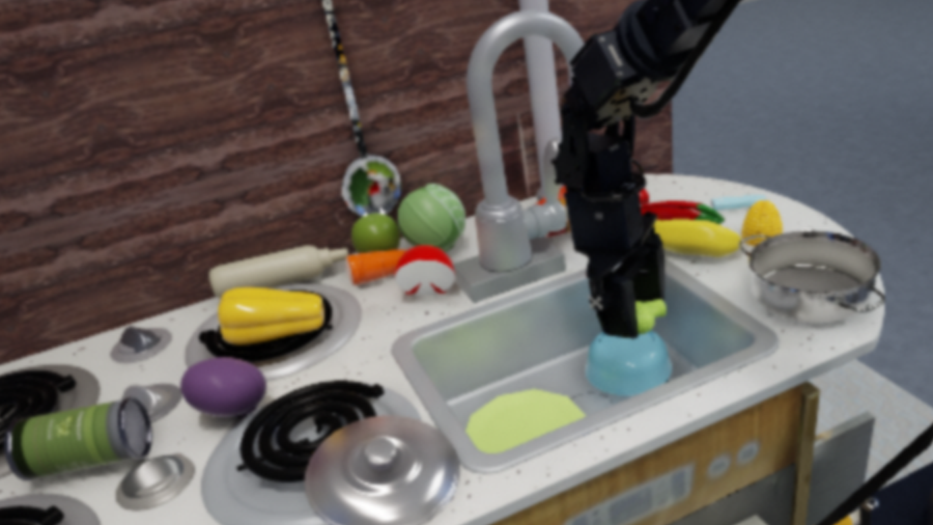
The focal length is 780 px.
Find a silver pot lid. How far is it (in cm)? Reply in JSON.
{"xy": [367, 471], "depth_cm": 48.5}
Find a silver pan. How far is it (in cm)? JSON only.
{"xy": [789, 278], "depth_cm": 65.0}
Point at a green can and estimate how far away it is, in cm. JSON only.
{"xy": [33, 460], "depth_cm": 52.7}
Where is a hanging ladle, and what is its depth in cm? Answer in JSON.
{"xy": [377, 174], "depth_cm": 76.5}
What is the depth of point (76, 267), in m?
0.686
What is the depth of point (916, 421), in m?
1.217
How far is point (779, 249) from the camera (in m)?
0.655
